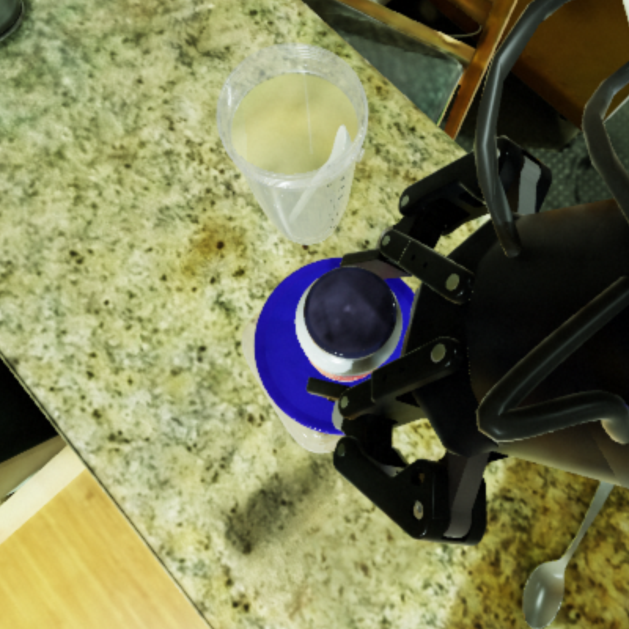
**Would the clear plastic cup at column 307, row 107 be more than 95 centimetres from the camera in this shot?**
no

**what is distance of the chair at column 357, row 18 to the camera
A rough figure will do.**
That's 93 centimetres.

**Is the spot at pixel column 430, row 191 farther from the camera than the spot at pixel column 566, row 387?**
yes

